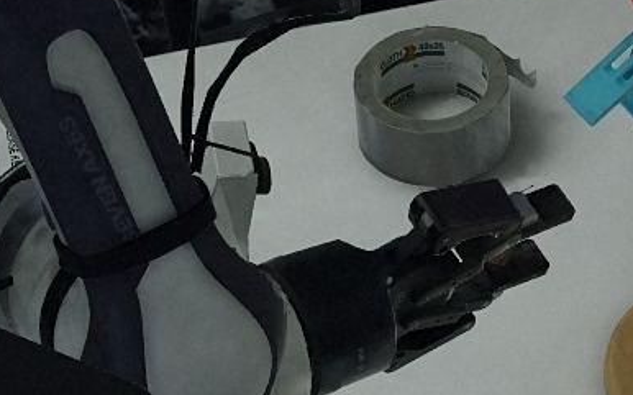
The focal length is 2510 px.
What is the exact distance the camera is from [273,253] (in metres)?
1.60

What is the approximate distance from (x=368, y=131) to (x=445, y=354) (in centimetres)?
17.5

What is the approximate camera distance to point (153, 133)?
1059mm

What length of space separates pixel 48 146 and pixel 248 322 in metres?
0.13

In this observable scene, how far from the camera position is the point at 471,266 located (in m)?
1.31

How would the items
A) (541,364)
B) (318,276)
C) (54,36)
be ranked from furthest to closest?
(541,364), (318,276), (54,36)

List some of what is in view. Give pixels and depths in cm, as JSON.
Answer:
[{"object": "grey tape roll", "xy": [445, 59], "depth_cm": 166.7}]

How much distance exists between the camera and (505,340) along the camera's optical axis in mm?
1534

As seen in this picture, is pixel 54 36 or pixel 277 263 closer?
pixel 54 36

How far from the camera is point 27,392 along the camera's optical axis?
2.135 feet

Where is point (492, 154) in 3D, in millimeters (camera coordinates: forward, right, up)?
(1631, 115, 28)

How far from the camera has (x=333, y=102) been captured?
5.553 ft

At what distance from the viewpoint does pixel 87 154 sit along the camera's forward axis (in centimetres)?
104.7

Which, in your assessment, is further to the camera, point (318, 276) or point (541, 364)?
point (541, 364)

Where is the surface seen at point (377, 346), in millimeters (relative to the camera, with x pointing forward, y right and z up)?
(1282, 31, -76)

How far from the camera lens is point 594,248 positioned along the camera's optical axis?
1581mm

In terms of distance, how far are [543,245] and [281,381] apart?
380mm
